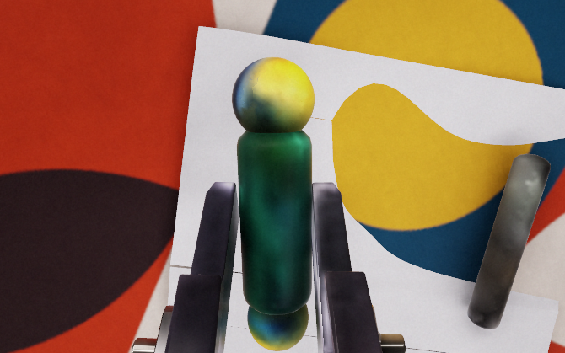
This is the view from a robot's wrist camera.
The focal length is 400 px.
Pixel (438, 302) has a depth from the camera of 8.4 inches.
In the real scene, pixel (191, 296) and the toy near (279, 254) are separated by 1.4 inches, point to point.
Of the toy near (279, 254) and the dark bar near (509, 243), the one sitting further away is the dark bar.
